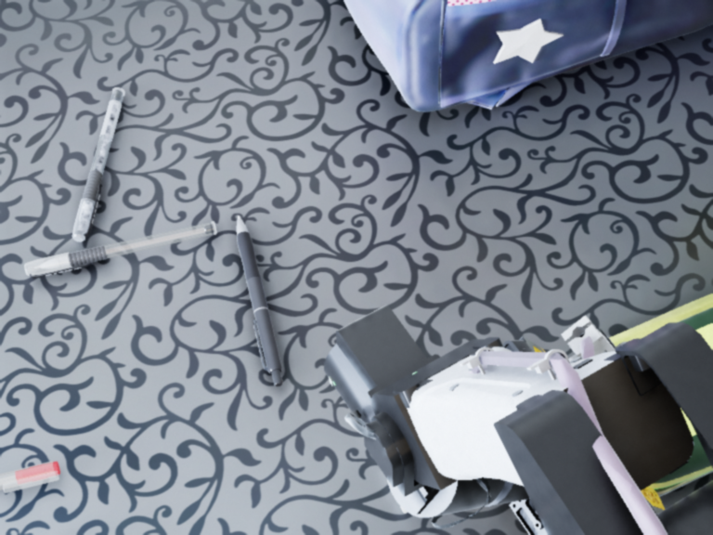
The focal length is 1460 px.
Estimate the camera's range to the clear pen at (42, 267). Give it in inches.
44.1 inches
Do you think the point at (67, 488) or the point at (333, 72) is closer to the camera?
The point at (67, 488)
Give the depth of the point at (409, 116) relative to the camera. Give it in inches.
47.2 inches
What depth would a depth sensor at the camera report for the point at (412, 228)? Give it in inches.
44.9 inches
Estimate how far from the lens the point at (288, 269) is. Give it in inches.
44.3 inches
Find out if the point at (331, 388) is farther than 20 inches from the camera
Yes
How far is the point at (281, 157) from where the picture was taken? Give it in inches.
46.5 inches
